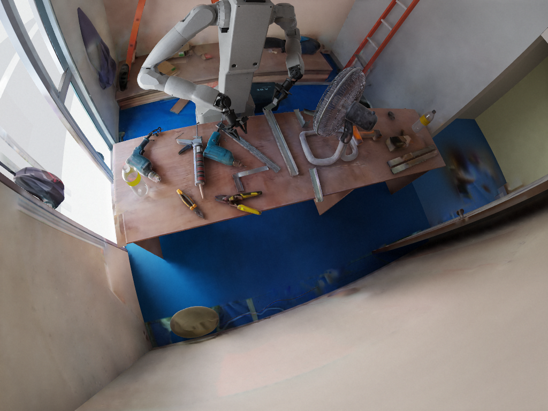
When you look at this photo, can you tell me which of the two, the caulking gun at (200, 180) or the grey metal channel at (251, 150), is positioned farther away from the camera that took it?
grey metal channel
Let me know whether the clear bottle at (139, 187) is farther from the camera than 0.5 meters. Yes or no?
yes
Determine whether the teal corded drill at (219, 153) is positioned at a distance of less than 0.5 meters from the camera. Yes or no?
no
